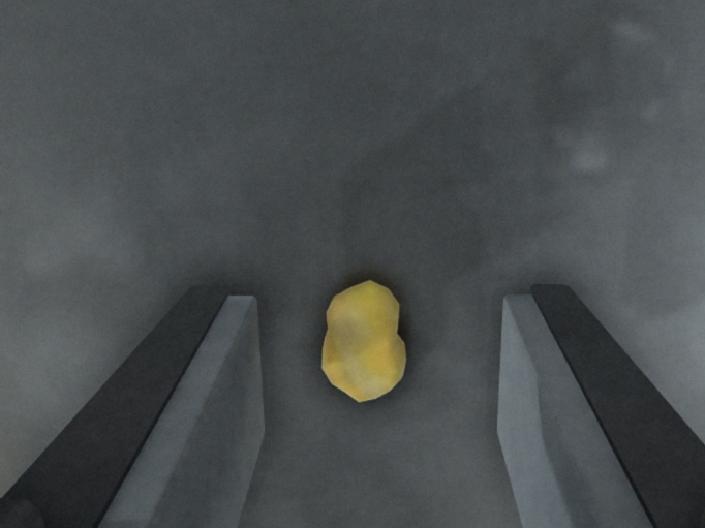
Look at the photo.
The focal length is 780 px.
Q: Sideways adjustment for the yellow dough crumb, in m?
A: 0.002 m left
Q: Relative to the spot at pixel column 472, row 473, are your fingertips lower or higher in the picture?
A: Higher
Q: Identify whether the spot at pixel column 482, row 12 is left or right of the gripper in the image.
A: Right
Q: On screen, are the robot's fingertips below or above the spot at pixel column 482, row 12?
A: Below
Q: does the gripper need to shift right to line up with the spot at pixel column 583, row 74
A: Yes
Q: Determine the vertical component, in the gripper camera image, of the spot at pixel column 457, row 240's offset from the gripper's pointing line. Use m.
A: 0.011 m up
